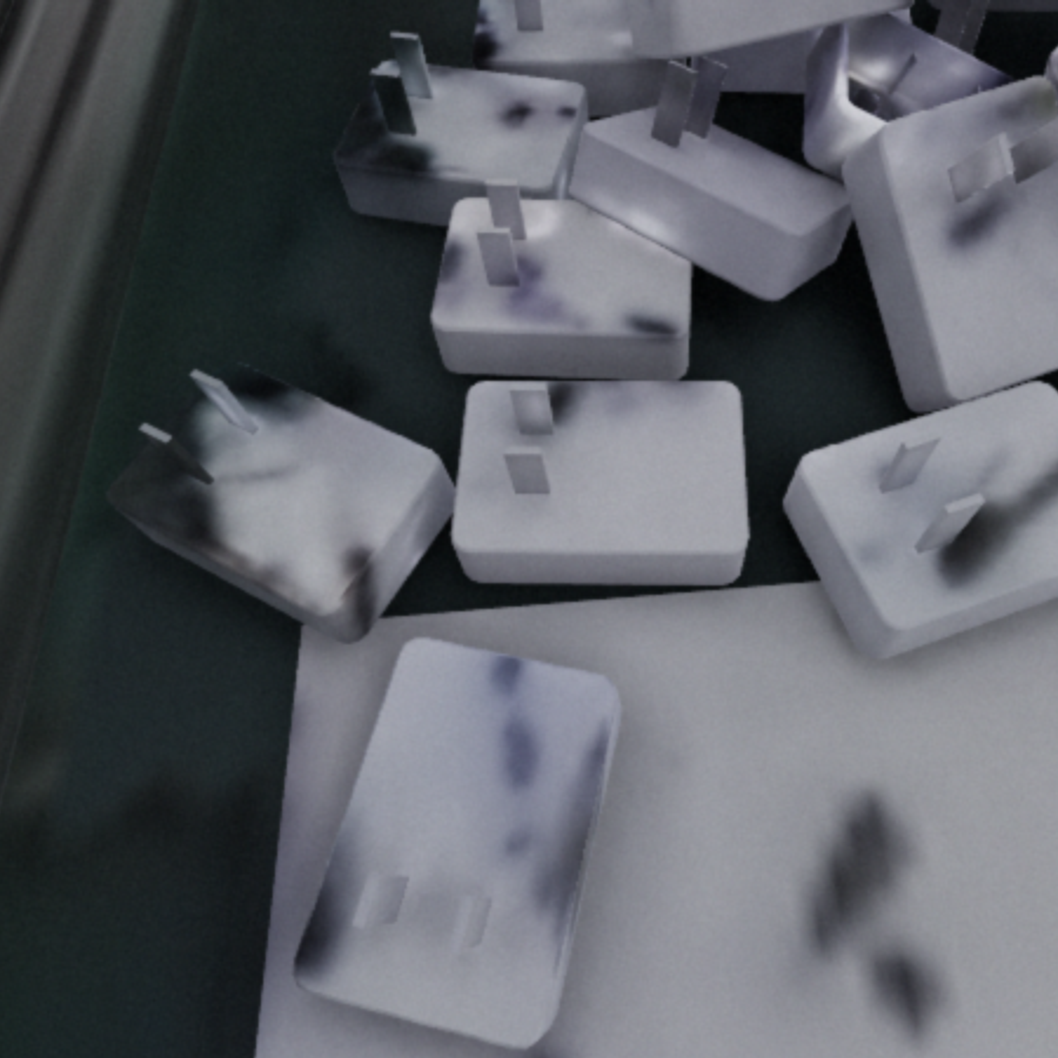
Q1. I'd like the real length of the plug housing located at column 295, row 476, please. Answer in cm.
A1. About 5.5 cm

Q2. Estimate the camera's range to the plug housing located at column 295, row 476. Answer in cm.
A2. About 13.8 cm

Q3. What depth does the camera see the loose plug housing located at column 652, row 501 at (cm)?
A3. About 13.5 cm

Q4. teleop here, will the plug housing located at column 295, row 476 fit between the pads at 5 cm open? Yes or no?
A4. Yes

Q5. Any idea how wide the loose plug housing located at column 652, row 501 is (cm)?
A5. About 5.2 cm

